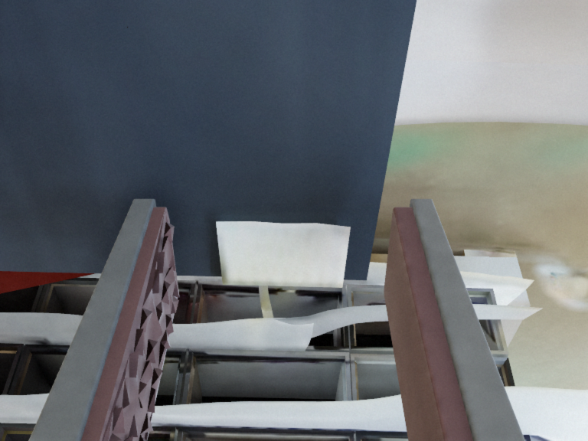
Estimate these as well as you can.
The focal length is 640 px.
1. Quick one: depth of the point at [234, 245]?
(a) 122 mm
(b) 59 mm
(a) 122 mm
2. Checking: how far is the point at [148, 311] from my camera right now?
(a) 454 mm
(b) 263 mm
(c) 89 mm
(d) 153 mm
(c) 89 mm
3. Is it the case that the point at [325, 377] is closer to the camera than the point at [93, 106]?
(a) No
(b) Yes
(a) No
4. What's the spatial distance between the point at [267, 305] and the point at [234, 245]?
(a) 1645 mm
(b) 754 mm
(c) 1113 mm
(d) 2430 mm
(b) 754 mm
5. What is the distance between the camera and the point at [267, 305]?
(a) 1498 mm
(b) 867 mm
(b) 867 mm
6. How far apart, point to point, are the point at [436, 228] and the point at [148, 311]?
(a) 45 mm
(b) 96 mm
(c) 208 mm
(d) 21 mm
(a) 45 mm
